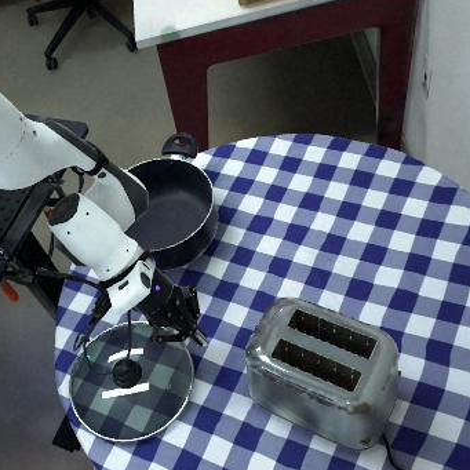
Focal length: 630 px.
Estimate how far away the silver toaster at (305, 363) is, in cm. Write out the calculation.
True span ≈ 25.8 cm
Opposite edges: (249, 337), (395, 404)
Span in the image = sqrt((395 - 249)^2 + (404 - 337)^2) = 161 px
Depth = focal length * true span / span in the image = 630 * 25.8 / 161 = 101.0 cm
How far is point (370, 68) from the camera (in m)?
2.462
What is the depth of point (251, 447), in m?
1.088
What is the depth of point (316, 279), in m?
1.230
